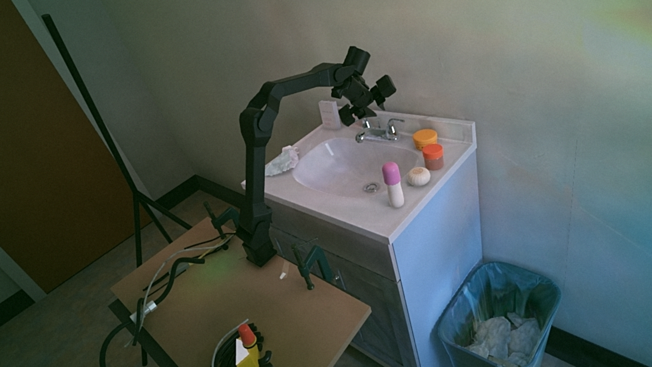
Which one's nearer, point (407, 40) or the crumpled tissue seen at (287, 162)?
point (407, 40)
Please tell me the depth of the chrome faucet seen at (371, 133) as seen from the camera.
50.0 inches
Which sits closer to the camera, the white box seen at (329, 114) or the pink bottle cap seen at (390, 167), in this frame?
the pink bottle cap
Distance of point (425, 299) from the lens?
45.7 inches
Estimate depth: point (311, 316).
34.2 inches
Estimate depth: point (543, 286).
49.9 inches
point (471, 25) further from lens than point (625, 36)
yes
